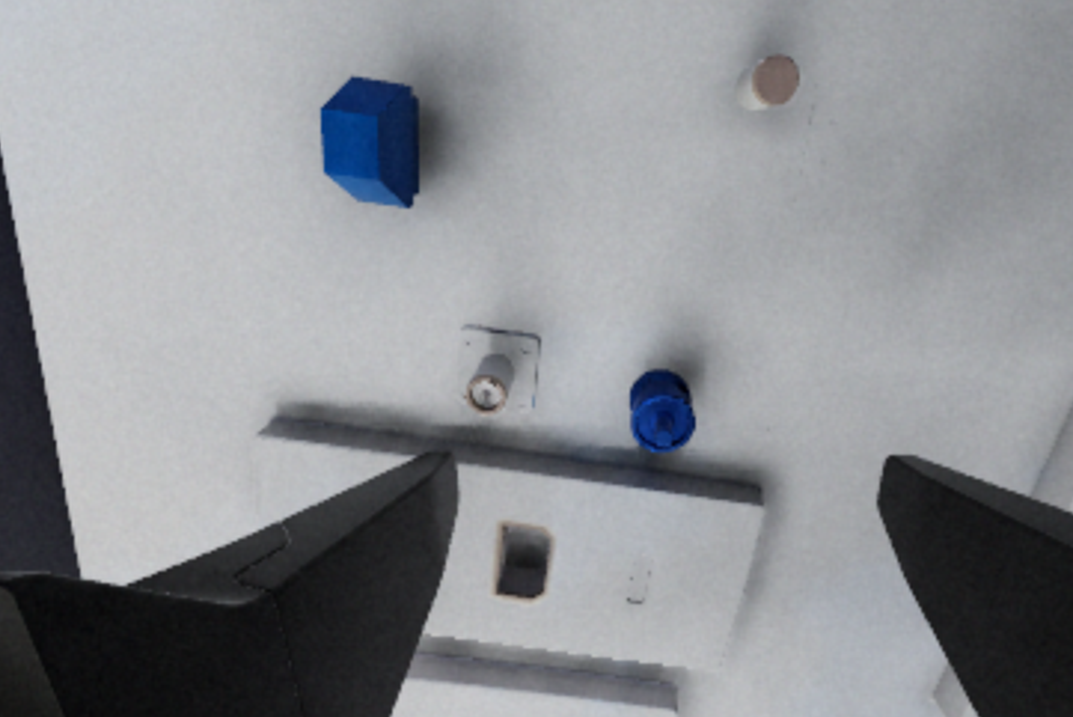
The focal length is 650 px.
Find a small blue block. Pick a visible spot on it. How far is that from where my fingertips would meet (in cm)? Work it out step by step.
Where the fingertips would meet: at (669, 483), depth ≈ 11.2 cm
Small blue block: at (378, 138), depth ≈ 10.3 cm
Ahead = object depth - fingertip depth = 10.3 - 11.2 = -0.9 cm
Right of the fingertips ≈ -4.7 cm
Down from the fingertips ≈ -5.6 cm
Total distance = sqrt(ahead^2 + right^2 + down^2) = sqrt((-0.9)^2 + (-4.7)^2 + (-5.6)^2) = 7.4 cm
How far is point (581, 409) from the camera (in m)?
0.148
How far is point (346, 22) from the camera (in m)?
0.119
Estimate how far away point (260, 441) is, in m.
0.142
